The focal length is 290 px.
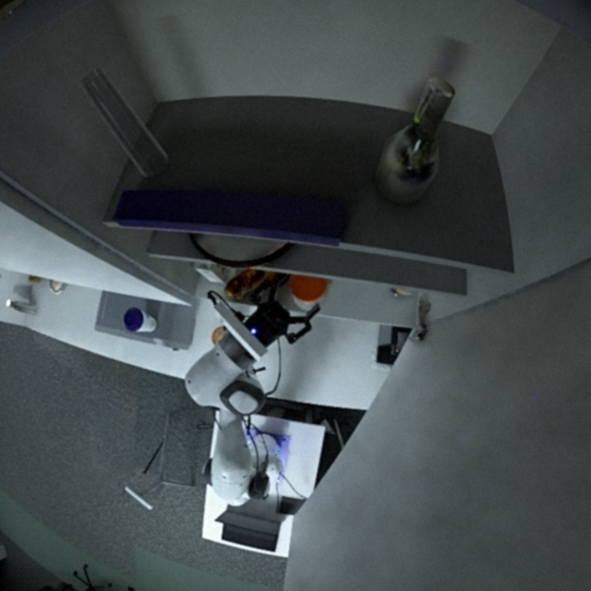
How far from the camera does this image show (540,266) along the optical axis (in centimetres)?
25.2

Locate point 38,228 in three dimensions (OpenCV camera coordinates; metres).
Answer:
(-0.323, -0.083, 0.264)

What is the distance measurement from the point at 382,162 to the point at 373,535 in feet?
1.470

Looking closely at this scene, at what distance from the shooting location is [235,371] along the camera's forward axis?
58.5 cm

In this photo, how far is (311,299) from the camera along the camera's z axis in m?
0.583

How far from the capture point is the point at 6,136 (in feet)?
0.518

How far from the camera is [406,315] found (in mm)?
694

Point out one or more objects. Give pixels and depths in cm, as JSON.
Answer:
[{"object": "dark bottle", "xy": [417, 163], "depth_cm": 25.9}, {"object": "blue flat box", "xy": [201, 211], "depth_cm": 31.4}, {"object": "tall glass", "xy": [131, 131], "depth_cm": 27.3}, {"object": "laptop", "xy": [238, 523], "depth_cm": 117.2}]

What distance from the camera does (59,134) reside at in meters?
0.229

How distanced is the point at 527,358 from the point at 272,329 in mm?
477

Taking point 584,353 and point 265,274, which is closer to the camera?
point 584,353

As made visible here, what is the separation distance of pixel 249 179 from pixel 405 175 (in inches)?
7.36

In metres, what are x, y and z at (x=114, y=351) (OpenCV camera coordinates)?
(-1.005, 0.313, 1.402)

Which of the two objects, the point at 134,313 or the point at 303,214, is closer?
the point at 303,214

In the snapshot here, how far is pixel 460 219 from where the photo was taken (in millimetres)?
321

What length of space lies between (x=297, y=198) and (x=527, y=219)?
0.942 feet

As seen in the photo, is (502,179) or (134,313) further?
(134,313)

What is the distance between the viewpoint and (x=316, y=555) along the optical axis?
1.162 feet
